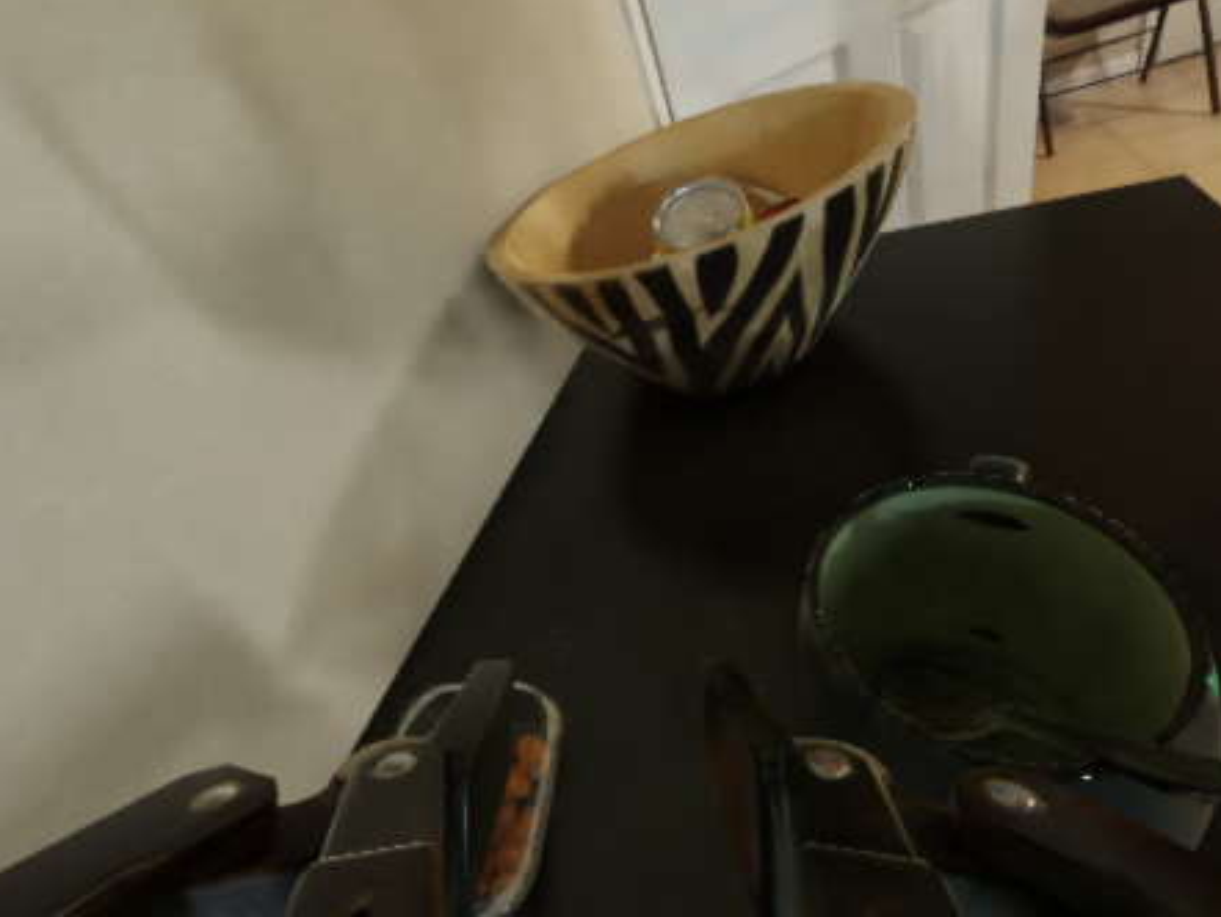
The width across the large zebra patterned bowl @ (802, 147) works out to 22.7 cm.
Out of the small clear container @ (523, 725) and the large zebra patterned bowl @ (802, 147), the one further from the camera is the large zebra patterned bowl.
